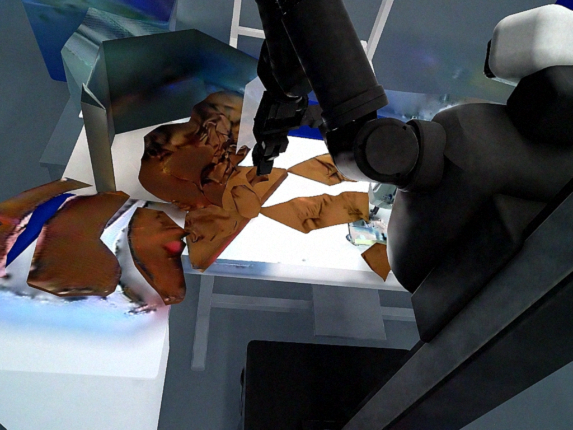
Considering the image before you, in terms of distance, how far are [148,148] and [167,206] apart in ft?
0.489

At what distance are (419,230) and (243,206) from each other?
611 millimetres

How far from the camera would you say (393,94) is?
2238 millimetres

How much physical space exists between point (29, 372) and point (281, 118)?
684mm

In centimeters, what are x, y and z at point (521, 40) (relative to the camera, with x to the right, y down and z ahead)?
(31.4, -23.3, 60.8)

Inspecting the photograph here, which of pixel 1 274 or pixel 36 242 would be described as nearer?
pixel 1 274

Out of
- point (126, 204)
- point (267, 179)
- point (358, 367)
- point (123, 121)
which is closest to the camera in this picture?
point (126, 204)

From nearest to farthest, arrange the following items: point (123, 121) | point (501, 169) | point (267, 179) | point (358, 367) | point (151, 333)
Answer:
point (501, 169) < point (151, 333) < point (267, 179) < point (123, 121) < point (358, 367)

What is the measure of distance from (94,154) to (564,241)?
3.181 ft

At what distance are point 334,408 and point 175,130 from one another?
3.122 ft

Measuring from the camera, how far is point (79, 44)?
1968 millimetres

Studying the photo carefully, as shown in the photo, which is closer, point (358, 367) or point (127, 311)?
point (127, 311)

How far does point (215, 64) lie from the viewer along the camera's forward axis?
1296mm

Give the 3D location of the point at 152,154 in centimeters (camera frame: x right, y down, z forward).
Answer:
(-32.2, -14.4, 109.3)

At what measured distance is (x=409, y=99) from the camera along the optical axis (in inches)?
86.81

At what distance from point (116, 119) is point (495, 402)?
1.151 meters

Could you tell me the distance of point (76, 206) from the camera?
3.456ft

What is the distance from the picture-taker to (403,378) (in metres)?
0.822

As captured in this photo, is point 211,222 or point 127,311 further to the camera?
point 211,222

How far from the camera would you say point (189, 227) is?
1099 mm

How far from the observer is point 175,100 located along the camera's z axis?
137.0cm

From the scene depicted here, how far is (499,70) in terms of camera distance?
64.4 cm

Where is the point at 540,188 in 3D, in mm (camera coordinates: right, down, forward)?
(328, -34, 588)
